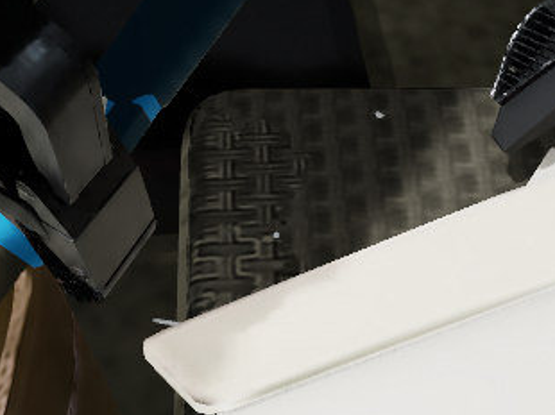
**Question:** How far would I have to move to get from the surface at x=244, y=330 to the blue utility knife @ x=174, y=2 in a straight line?
**Answer:** ~14 centimetres

**Question:** Depth to the surface at x=412, y=210, please.
**Answer:** ~37 centimetres

**Question:** does the blue utility knife @ x=174, y=2 sit further than 20 centimetres away from the lens
Yes or no?
**Answer:** Yes

**Question:** So how far away from us is the surface at x=344, y=47 in this picture?
**Answer:** ~70 centimetres

**Question:** Is the surface at x=376, y=185 located more distant from the camera compared to the surface at x=52, y=140? Yes or no?
**Answer:** Yes

**Question:** Could you check if the surface at x=466, y=308 is closer to the camera than 76 centimetres? Yes or no?
**Answer:** Yes

**Question:** What is the distance between the camera and the surface at x=294, y=25?
**Answer:** ~70 centimetres

